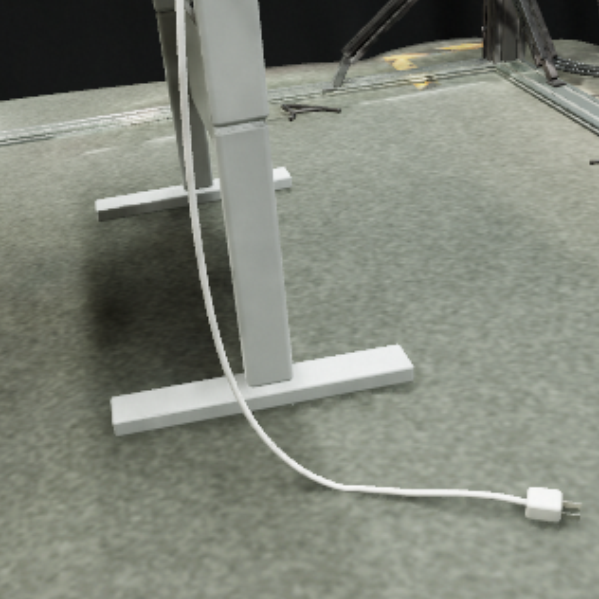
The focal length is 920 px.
<question>which of the white power cord at x=544, y=510 and the surface at x=480, y=325 does the camera see from farther away
Answer in a sentence.</question>
<answer>It's the surface at x=480, y=325.</answer>
<question>Determine whether the surface at x=457, y=112 or the surface at x=127, y=232 is closer to the camera. Answer in a sentence.</question>
<answer>The surface at x=127, y=232 is the nearer one.</answer>
<question>Of the two, the surface at x=84, y=235 and the surface at x=389, y=268, which one is farther back? Answer in a sentence.</question>
<answer>That would be the surface at x=84, y=235.</answer>
<question>Can you tell how far the surface at x=429, y=186 is from the camera? Roughly is fine. Answer in a sentence.</question>
<answer>It's roughly 177 cm from the lens.</answer>
<question>Tell me the distance from the viewpoint to the surface at x=558, y=457. Roughly is fine. Tell me briefly.</question>
<answer>Somewhere near 104 cm.</answer>
<question>distance between the surface at x=429, y=186 and the white power cord at x=544, y=510? Roughly is fine. Answer in a sentence.</question>
<answer>The distance is about 93 cm.</answer>
<question>Straight-line distance, the surface at x=389, y=268 to the surface at x=84, y=235? Roughly is fine. Tell me briefly.</question>
<answer>Approximately 60 cm.</answer>
